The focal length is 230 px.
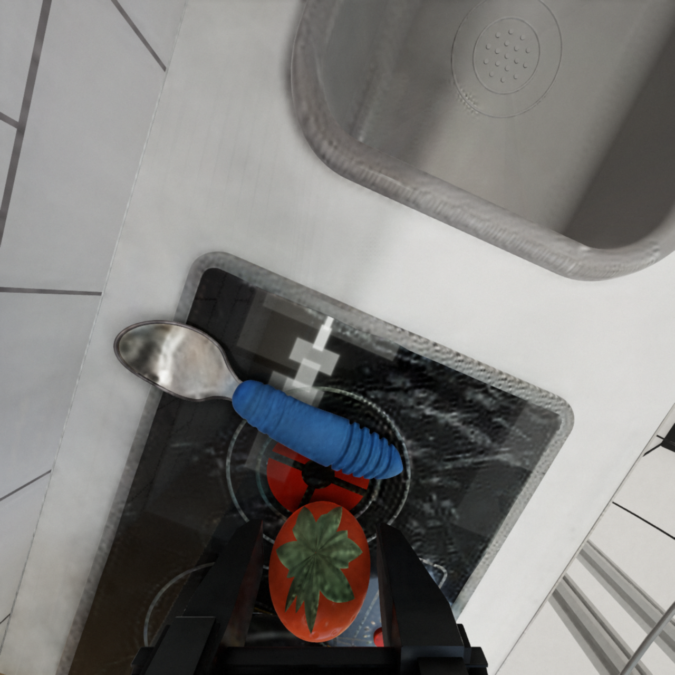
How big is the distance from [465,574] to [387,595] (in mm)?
80

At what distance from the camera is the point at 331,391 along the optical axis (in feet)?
0.36

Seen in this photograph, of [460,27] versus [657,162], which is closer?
[657,162]

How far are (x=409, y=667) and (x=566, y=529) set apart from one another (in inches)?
4.69

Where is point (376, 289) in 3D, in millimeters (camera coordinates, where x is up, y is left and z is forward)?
(22, -18, 107)

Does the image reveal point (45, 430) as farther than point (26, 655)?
No

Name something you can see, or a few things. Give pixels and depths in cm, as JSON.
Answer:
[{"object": "red strawberry", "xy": [331, 557], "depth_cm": 8.8}, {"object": "blue handled spoon", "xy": [285, 418], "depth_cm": 9.6}]

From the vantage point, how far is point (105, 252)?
0.10 m

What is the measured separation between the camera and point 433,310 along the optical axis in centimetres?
10.8

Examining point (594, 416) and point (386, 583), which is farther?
point (594, 416)

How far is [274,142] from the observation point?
9.9 cm

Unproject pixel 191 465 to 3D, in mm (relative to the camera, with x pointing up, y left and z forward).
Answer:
(-63, 72, 116)

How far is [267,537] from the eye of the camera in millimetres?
121

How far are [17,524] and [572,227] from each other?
33.5 centimetres

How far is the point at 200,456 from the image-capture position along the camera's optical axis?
11.5 cm

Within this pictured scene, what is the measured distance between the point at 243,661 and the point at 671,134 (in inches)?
10.27

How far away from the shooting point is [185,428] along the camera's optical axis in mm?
113

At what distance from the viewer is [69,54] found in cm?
7.0
